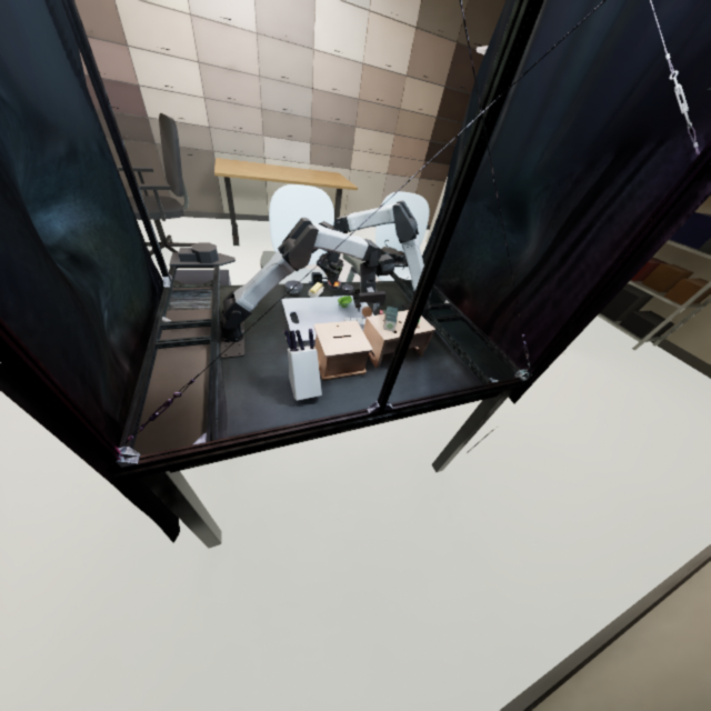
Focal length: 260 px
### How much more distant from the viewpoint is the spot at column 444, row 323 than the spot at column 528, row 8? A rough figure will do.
90 cm

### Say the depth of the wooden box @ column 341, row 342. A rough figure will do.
79 cm

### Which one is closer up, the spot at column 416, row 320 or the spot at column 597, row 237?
The spot at column 416, row 320

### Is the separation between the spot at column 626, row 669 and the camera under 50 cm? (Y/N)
N

